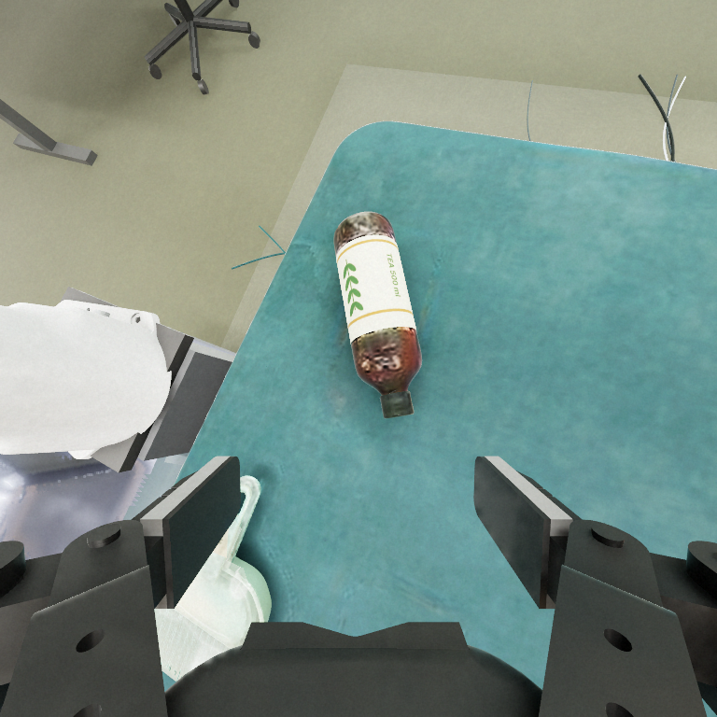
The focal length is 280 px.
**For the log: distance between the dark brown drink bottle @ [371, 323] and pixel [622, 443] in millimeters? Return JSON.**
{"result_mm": 251}

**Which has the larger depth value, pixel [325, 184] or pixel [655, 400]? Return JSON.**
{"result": "pixel [325, 184]"}

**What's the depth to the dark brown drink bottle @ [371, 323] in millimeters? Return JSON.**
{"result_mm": 243}

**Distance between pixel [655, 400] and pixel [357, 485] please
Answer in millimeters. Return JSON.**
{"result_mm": 287}

